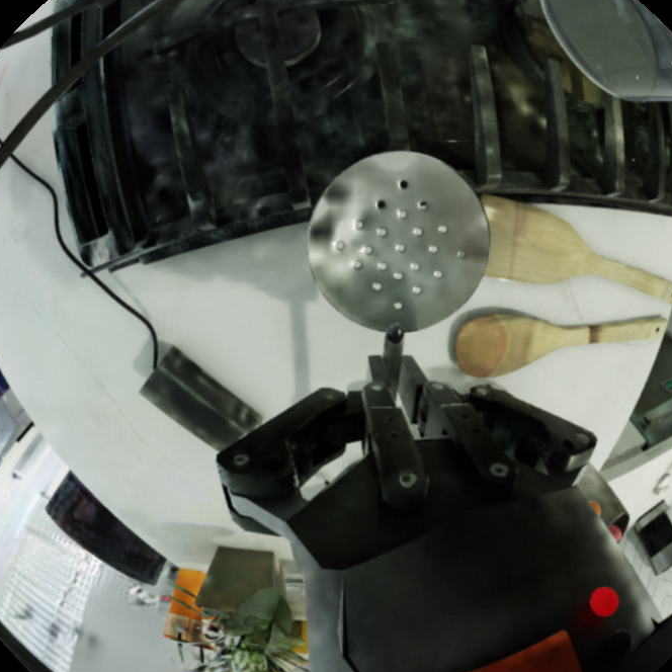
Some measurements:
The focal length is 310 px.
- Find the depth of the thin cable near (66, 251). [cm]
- 16.7 cm.
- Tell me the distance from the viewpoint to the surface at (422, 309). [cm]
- 15.0 cm.
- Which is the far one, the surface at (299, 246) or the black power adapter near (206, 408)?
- The black power adapter near (206, 408).
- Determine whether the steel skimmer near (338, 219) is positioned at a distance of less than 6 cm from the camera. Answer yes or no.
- No.
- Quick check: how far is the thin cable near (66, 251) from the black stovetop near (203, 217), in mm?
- 122 mm.
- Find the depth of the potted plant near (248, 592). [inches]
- 15.0 in.
